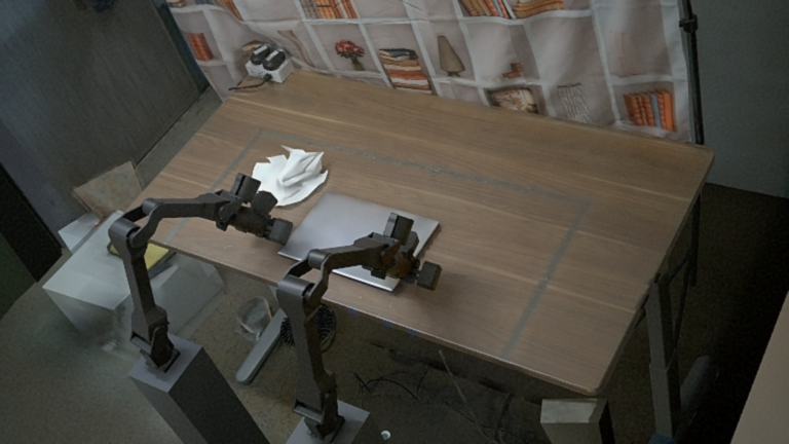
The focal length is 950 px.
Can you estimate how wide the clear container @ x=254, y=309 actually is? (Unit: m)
About 0.14m
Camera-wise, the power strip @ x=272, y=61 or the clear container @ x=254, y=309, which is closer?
The power strip
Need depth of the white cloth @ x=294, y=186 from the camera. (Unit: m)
About 2.57m
